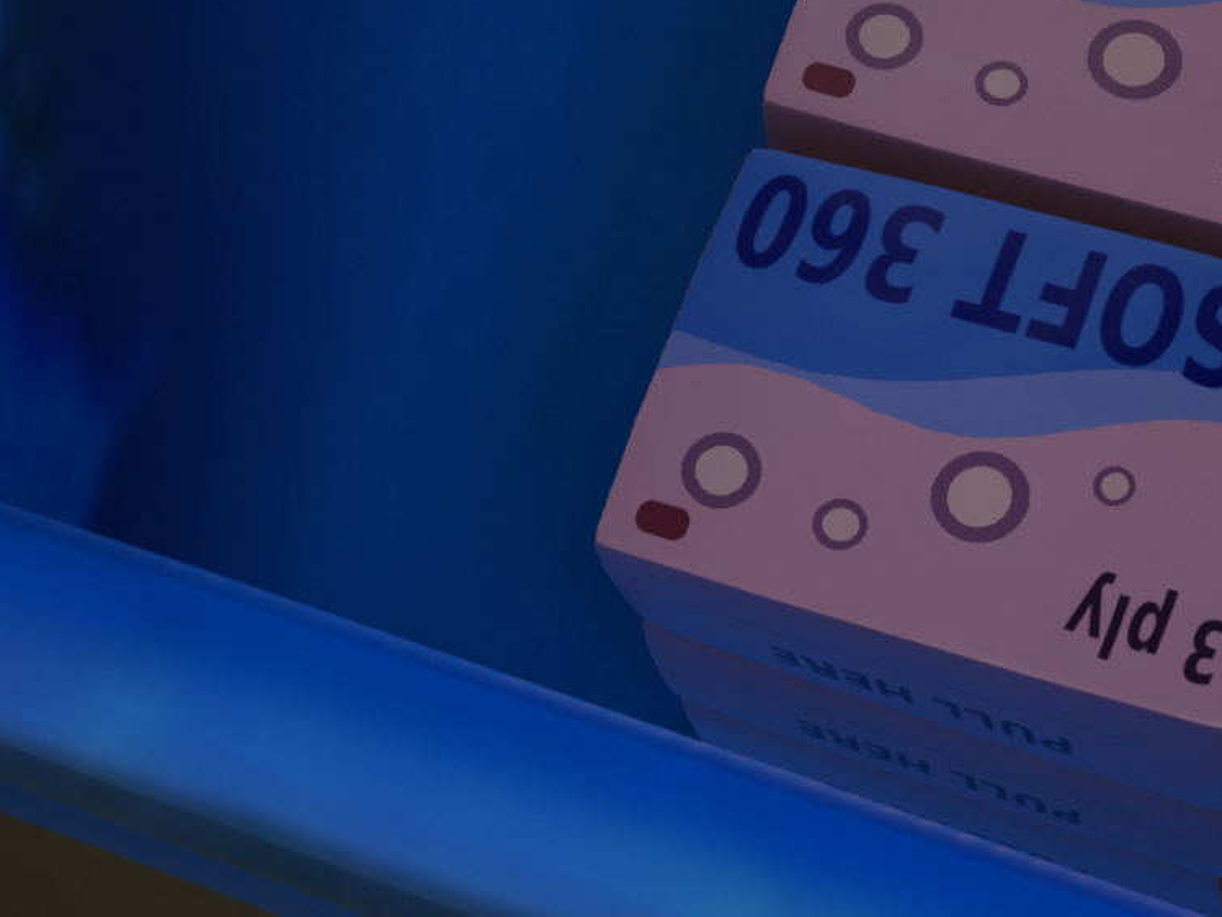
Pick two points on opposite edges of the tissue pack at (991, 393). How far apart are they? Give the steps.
Real span ≈ 9.9 cm
Endpoints: (899, 709), (1044, 214)
Span in pixels = √((1044 - 899)² + (709 - 214)²) = 516 px
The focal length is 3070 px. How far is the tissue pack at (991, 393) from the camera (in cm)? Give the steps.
Distance from the camera = focal length · real span / span in pixels = 3070 · 9.9 / 516 = 58.9 cm
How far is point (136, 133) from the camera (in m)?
0.452
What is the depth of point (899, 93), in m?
0.606
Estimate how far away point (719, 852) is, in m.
0.284
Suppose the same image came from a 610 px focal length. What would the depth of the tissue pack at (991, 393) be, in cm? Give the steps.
Distance from the camera = focal length · real span / span in pixels = 610 · 9.9 / 516 = 11.7 cm
